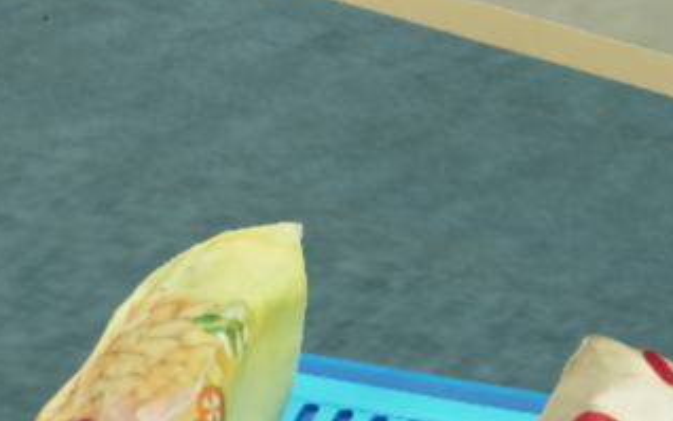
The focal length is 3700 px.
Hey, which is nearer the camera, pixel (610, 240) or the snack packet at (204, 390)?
the snack packet at (204, 390)

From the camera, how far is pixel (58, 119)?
103.6 centimetres

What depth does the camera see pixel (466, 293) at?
95.1 centimetres

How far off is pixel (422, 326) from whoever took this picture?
94.2 centimetres

